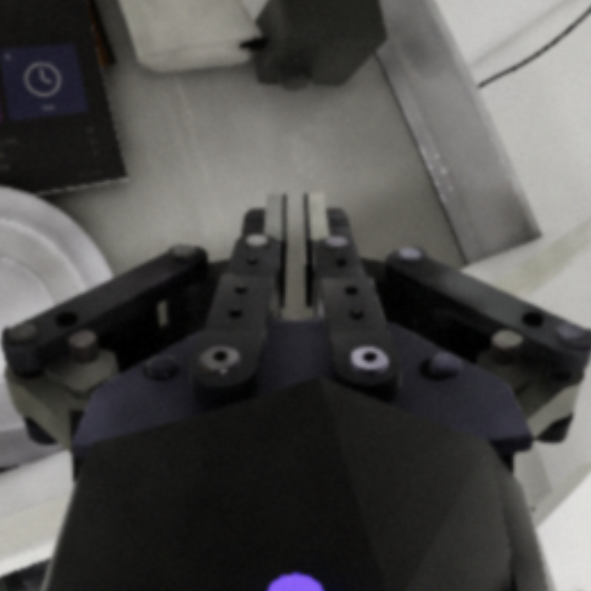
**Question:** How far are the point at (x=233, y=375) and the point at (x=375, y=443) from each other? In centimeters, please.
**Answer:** about 4.0 cm

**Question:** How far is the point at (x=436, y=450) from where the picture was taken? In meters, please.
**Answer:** about 0.073 m

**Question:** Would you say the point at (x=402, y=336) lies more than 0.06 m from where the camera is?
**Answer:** yes

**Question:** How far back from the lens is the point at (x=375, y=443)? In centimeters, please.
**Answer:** about 6.8 cm

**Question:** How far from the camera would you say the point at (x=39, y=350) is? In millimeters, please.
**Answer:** about 117 mm

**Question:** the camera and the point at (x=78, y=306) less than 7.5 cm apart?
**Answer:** no

